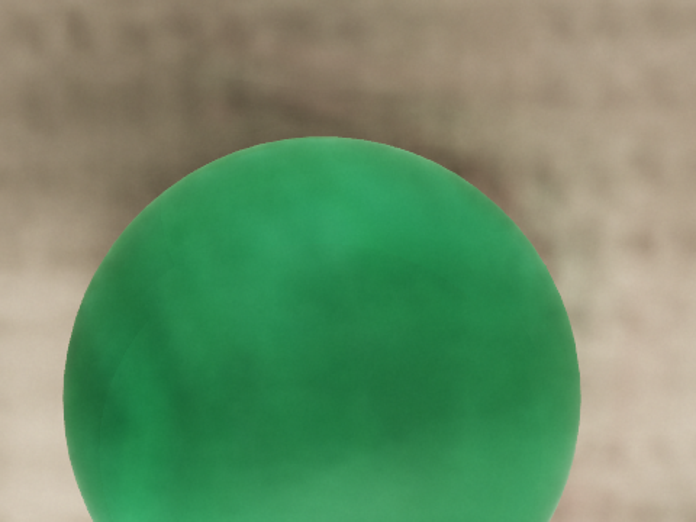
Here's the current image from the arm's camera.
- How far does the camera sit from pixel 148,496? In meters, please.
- 0.090 meters.
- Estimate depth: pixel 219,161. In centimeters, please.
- 10.6 centimeters.
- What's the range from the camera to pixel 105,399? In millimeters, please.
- 93 millimeters.
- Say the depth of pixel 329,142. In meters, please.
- 0.105 meters.
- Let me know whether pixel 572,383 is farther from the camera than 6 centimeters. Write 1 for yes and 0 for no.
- 1
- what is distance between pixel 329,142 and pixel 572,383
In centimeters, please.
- 3.8 centimeters.
